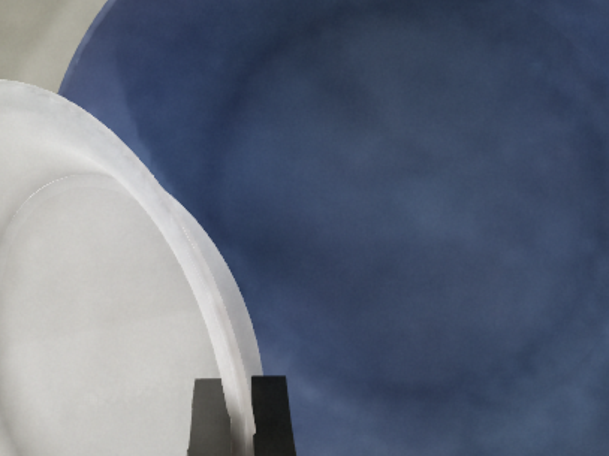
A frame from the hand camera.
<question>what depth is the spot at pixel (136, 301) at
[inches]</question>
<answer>7.9 in</answer>
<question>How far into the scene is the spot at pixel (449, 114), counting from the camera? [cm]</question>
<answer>25.9 cm</answer>
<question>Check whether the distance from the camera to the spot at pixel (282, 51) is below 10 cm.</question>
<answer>nope</answer>
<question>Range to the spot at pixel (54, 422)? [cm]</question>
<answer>22.3 cm</answer>
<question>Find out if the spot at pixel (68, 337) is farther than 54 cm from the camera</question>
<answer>nope</answer>
